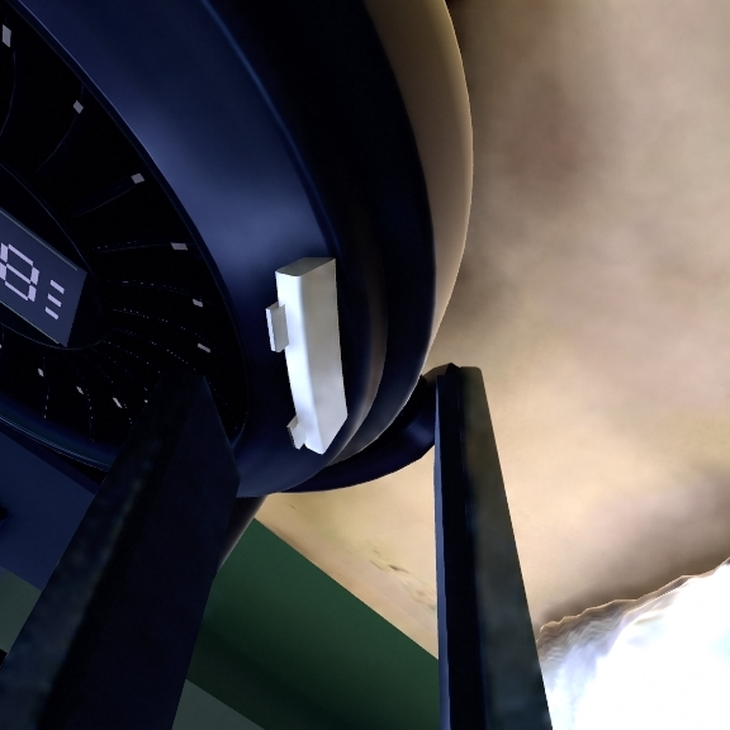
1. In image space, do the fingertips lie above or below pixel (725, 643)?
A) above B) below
A
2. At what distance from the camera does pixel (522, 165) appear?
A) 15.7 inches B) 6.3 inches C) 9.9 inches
B
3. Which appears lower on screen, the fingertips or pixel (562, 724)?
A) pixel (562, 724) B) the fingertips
A
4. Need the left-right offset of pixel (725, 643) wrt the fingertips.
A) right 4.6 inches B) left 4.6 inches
A
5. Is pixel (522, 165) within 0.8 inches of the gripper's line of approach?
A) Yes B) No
B
